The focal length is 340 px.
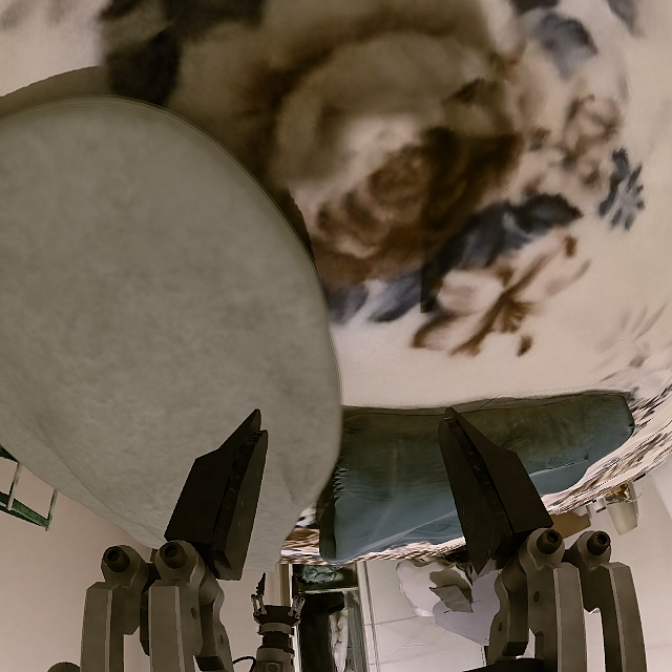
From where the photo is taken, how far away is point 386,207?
0.096m

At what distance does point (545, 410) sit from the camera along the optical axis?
19.7cm

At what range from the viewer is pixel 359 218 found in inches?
3.86

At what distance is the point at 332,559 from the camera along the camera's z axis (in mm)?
230

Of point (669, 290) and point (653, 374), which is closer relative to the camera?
point (669, 290)

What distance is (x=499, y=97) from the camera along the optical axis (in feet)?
0.235

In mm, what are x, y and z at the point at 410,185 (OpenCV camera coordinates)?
(22, -44, 91)

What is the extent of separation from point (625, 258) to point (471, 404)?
0.385 ft

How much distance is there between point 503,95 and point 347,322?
3.84 inches

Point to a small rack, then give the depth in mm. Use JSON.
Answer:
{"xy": [32, 517], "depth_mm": 572}

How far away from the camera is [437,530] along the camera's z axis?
32.1 cm

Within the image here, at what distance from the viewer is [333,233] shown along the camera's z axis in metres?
0.101

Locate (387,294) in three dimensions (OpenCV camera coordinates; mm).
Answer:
(19, -15, 121)

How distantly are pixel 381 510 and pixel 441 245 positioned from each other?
0.473ft

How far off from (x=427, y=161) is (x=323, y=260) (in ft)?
0.151

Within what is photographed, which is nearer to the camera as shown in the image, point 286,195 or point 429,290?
point 286,195

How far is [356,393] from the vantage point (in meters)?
0.167

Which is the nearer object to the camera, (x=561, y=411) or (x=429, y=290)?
(x=429, y=290)
